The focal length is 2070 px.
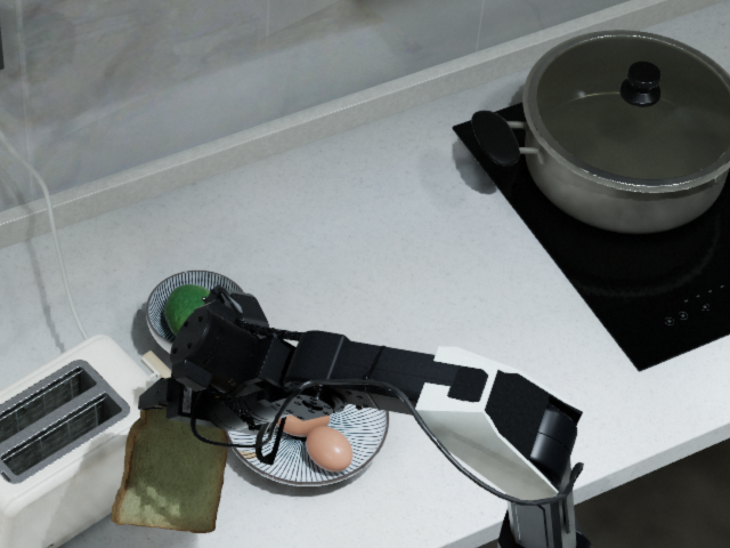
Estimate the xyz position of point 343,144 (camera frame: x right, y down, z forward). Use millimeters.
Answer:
(-26, -160, 2552)

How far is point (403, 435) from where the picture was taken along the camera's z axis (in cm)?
227.1

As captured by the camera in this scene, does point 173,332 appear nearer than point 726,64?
Yes

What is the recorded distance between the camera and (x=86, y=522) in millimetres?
2144

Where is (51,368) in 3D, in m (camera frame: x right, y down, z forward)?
(-0.318, 0.096, 2.101)

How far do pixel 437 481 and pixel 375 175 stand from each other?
45.3cm

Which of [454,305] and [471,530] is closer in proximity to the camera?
[471,530]

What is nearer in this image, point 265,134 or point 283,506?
point 283,506

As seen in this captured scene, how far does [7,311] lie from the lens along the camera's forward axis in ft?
7.702

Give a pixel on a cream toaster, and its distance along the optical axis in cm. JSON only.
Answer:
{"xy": [69, 424], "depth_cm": 208.9}

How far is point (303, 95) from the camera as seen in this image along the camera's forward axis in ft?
8.224

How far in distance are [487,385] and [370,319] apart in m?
0.695

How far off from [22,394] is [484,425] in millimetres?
592

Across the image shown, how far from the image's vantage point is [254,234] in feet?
8.028

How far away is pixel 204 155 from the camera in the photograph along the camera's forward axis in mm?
2467

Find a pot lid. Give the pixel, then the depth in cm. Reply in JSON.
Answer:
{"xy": [639, 113], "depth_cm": 244.0}

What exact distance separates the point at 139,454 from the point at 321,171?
65.7 cm

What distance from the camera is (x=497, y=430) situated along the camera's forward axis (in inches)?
66.35

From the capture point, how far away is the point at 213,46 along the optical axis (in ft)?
7.760
